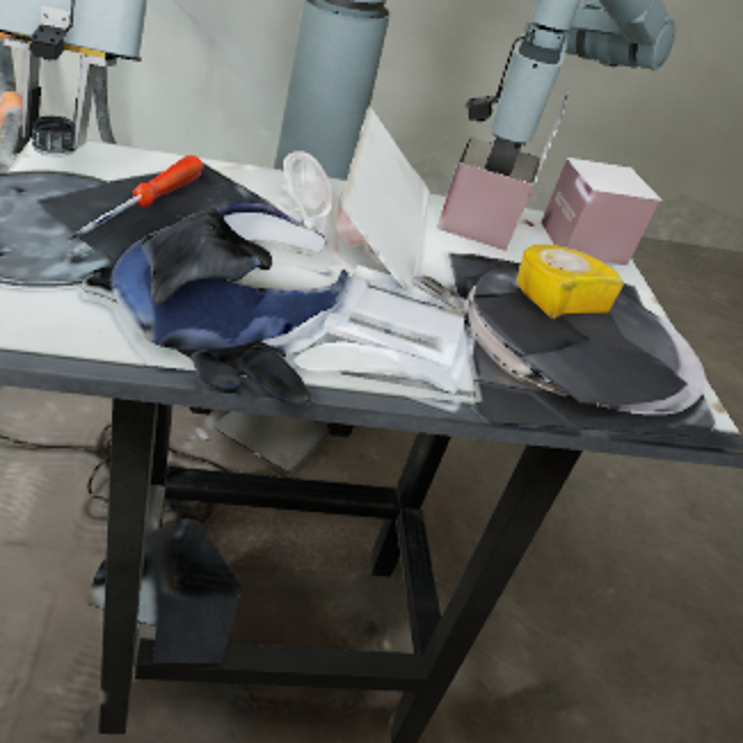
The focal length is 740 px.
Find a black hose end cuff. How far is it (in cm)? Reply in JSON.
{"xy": [60, 138], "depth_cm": 77.6}
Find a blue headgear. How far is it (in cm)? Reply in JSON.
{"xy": [275, 312], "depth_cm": 65.6}
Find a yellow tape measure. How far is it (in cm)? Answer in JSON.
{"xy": [597, 291], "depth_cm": 75.4}
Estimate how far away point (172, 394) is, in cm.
60.7
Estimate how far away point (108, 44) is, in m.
0.742
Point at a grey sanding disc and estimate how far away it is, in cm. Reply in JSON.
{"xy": [28, 250], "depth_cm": 70.8}
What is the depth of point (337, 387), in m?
0.639
